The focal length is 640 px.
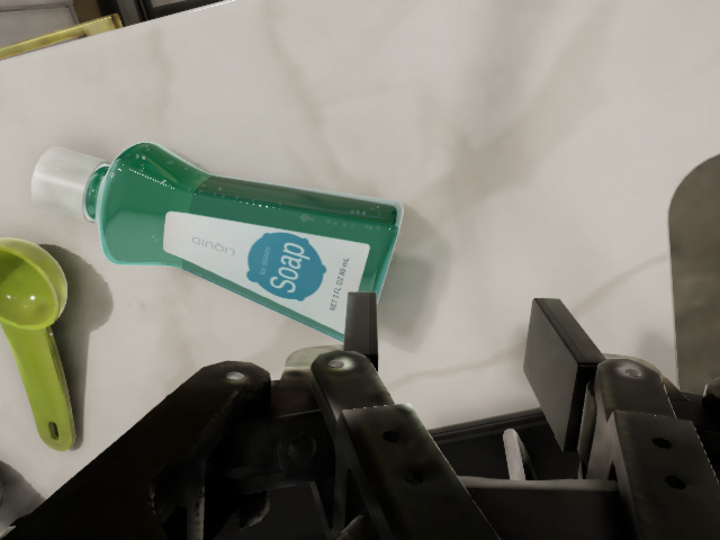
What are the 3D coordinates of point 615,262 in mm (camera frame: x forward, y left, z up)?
(234, -94, 3)

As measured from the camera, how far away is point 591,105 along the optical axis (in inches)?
8.39

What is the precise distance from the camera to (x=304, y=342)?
0.879 feet

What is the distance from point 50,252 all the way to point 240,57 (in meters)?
0.119

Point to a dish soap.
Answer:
(320, 246)

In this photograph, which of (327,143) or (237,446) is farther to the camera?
(327,143)

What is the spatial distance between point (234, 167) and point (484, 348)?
0.396ft

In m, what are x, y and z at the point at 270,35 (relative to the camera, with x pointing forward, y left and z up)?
(0.219, 0.031, 0.080)

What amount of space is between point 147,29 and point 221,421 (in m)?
0.171

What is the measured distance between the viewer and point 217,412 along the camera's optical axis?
0.103 meters

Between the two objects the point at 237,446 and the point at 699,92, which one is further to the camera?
the point at 699,92

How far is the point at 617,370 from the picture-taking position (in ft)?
0.401

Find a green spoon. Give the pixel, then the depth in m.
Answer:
(33,294), 0.273 m

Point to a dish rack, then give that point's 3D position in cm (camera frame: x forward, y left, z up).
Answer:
[518, 470], at (21.8, -5.4, -6.9)

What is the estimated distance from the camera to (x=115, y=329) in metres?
0.279

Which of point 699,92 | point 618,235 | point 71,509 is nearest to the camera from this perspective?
point 71,509

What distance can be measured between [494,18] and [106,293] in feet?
0.618

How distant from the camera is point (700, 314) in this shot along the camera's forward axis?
1.573 ft

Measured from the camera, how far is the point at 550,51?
20.8cm

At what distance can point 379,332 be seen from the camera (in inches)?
10.26
